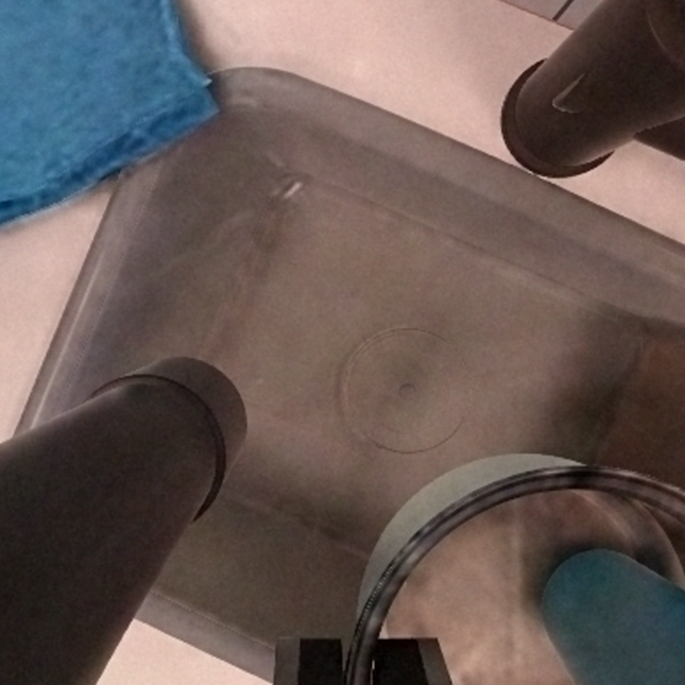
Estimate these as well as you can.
wrist-cam gripper alignment to the blue cloth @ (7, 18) ... 10.3 centimeters left / 16.4 centimeters up
fingertip advance needed to reach the blue cloth ... 5.3 centimeters
